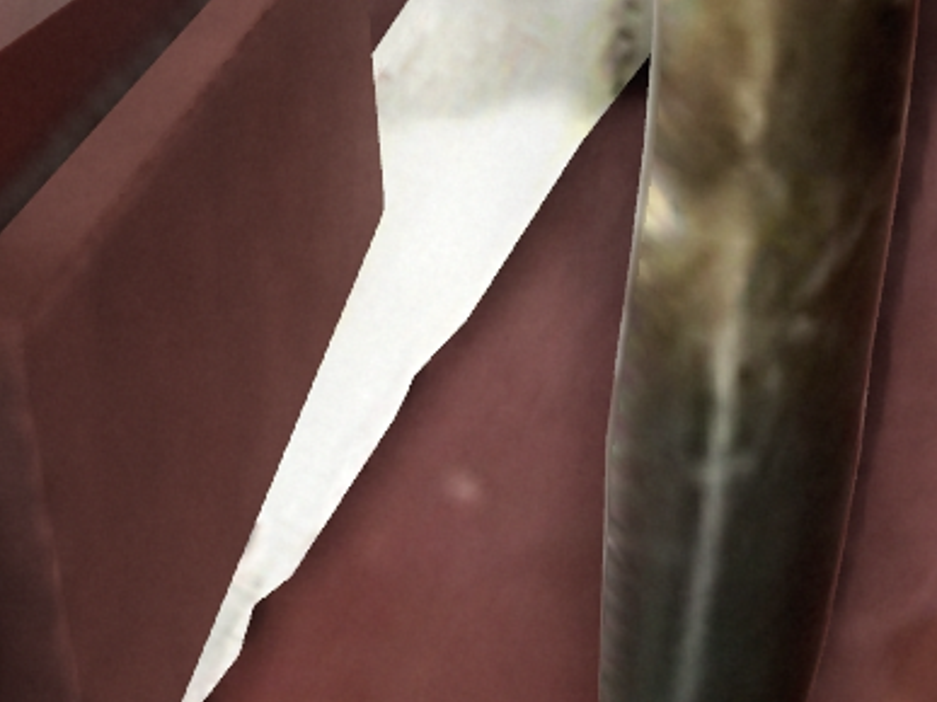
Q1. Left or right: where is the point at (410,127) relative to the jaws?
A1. left

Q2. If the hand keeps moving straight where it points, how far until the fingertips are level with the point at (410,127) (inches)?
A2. 0.6

